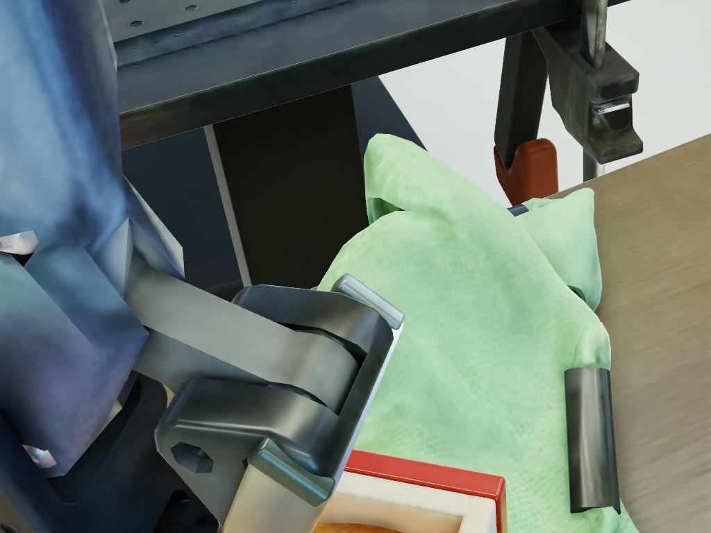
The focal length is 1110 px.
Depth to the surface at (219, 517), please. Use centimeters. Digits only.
14.4
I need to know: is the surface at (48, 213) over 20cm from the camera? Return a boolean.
false
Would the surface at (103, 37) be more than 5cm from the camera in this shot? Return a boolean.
true
